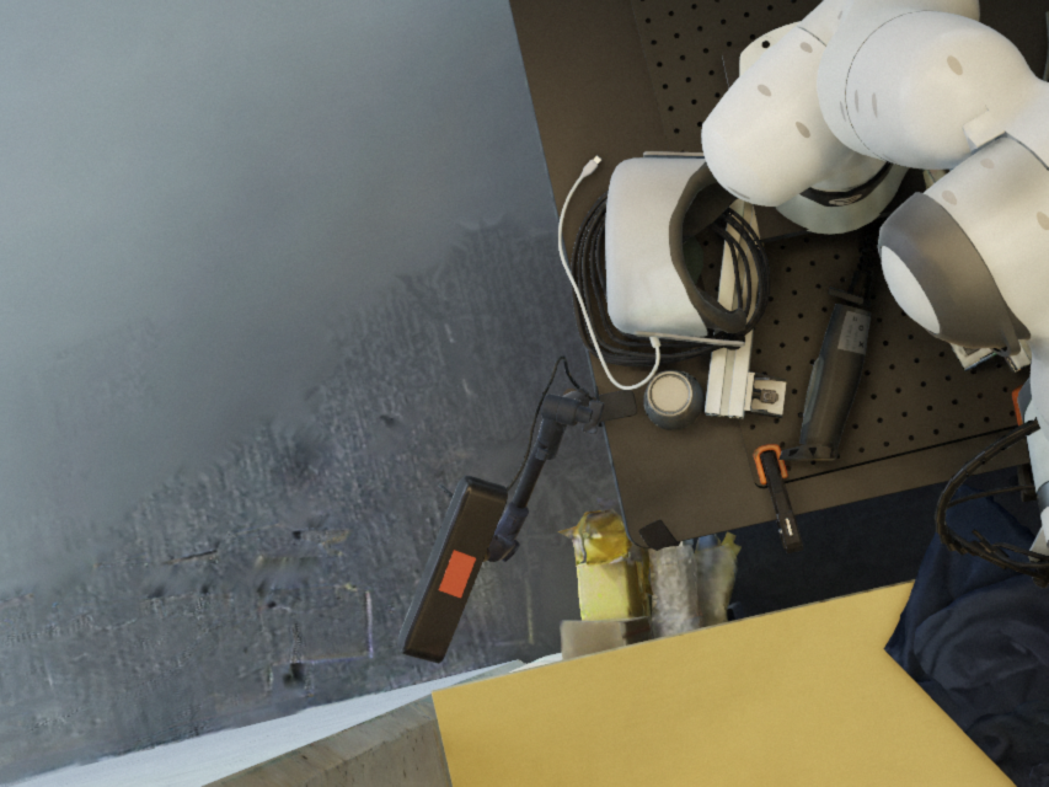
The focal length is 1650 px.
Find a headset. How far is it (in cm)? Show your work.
Location: (669, 214)
Endpoints: (675, 152), (675, 340)
Size in the image = 340 − 152 = 188 px
Physical size ≈ 19.5 cm
Depth = focal length × physical size / size in the image = 1650 × 19.5 / 188 = 171.1 cm
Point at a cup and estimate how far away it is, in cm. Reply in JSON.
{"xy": [668, 391], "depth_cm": 170.7}
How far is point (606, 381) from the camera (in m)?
1.790
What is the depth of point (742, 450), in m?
1.752
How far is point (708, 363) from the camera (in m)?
1.768
